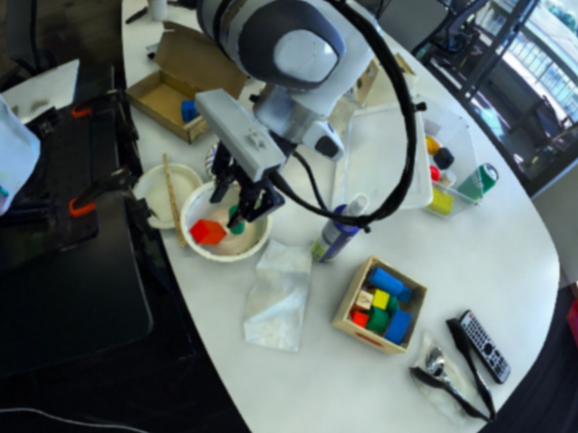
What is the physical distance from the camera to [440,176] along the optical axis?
0.65m

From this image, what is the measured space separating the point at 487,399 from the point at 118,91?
94.0 cm

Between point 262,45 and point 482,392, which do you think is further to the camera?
point 482,392

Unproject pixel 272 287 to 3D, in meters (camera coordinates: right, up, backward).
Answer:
(-0.027, -0.121, -0.474)

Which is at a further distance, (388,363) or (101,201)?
(388,363)

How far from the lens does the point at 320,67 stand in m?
0.24

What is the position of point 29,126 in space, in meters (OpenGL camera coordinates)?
(-0.472, 0.162, -0.347)

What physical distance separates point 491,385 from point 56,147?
98.3 centimetres

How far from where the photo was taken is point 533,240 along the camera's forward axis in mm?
677

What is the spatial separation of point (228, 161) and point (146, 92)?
1.462ft

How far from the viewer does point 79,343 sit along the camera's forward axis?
10.19 inches

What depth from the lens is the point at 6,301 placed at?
0.815 feet

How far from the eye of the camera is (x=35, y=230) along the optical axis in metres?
0.30

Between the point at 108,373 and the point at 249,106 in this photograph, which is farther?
the point at 108,373

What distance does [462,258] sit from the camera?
0.59 metres

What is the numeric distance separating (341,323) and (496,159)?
0.86m

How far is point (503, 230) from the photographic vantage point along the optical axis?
2.181 ft
